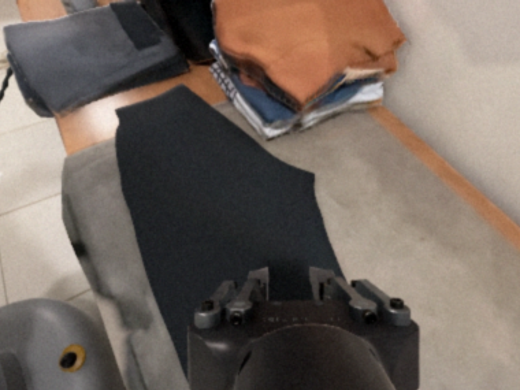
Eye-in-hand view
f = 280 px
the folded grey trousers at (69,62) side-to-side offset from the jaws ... 30.9 centimeters to the left
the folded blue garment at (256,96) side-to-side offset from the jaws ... 3.5 centimeters to the left
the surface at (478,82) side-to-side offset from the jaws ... 23.2 centimeters to the right
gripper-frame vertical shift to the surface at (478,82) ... 19.4 centimeters up
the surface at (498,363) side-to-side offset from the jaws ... 21.1 centimeters to the right
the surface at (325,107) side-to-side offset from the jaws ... 6.1 centimeters to the right
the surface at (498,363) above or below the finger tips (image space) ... below
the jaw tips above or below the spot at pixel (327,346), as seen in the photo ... above
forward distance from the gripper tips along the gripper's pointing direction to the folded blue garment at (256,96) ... 15.6 centimeters
